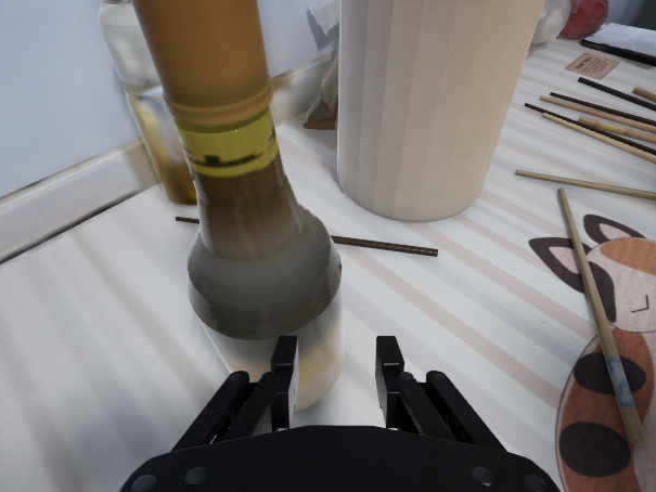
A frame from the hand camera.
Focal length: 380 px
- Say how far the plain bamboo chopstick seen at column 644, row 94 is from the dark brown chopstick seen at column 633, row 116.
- 68 millimeters.
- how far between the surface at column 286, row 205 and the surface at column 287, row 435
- 89 millimeters.
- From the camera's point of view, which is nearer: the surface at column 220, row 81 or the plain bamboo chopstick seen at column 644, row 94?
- The surface at column 220, row 81.
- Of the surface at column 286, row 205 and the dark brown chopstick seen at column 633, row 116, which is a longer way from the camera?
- The dark brown chopstick seen at column 633, row 116.
